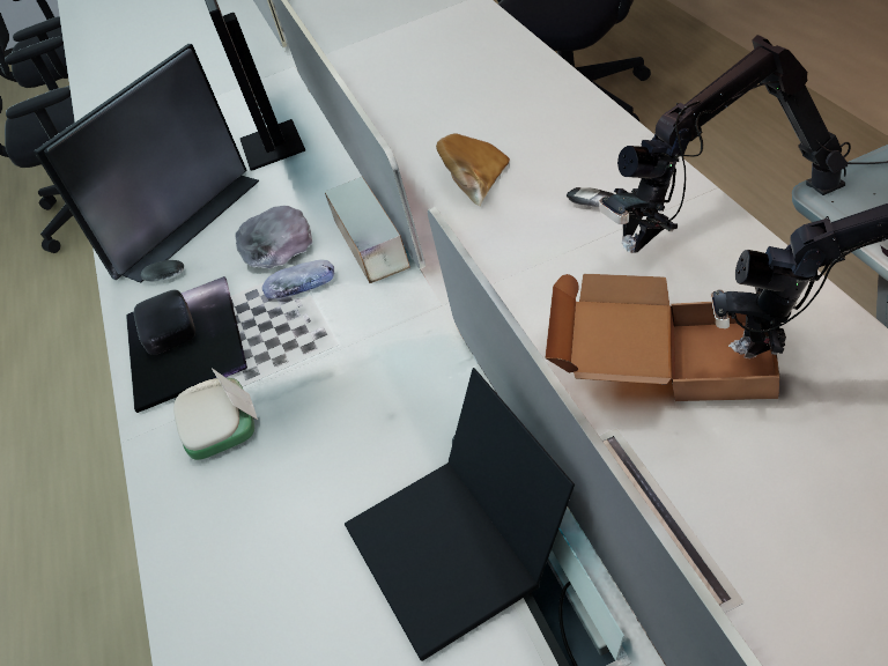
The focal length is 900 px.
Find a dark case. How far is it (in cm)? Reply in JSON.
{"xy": [165, 326], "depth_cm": 205.6}
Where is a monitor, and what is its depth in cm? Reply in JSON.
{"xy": [126, 152], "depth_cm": 224.4}
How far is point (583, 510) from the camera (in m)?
1.441
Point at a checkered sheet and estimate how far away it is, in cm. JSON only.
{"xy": [280, 347], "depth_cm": 202.4}
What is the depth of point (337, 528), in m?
1.641
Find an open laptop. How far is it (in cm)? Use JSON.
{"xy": [444, 552], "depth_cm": 153.9}
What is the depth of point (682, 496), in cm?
153.7
